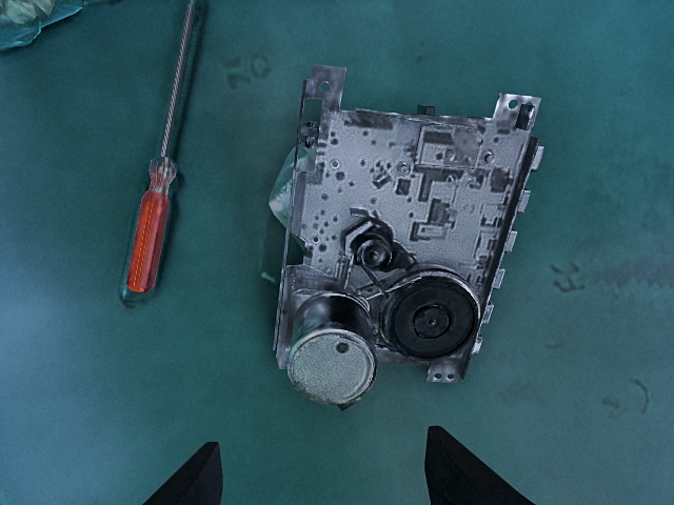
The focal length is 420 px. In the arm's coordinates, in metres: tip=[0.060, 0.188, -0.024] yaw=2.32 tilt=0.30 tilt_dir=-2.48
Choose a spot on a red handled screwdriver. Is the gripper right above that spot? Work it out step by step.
Red handled screwdriver: pixel (151, 235)
Going straight down, the gripper lands at: (319, 392)
Gap right in the image ≈ -0.069 m
Gap up in the image ≈ 0.055 m
Image right, in the arm's axes = (cos(yaw), sin(yaw)) = (cos(2.32), sin(2.32)) = (-0.681, 0.732)
Image up, in the arm's axes = (-sin(yaw), cos(yaw)) = (-0.732, -0.681)
Move = gap right * image right + gap up * image up = -0.069 * (-0.681, 0.732) + 0.055 * (-0.732, -0.681) = (0.007, -0.088) m
Target = tip + move = (0.060, 0.188) + (0.007, -0.088) = (0.067, 0.100) m
Length of the move = sqrt(0.007^2 + (-0.088)^2) = 0.088 m
Lined up (within 0.02 m)? 0.088 >= 0.02, so no
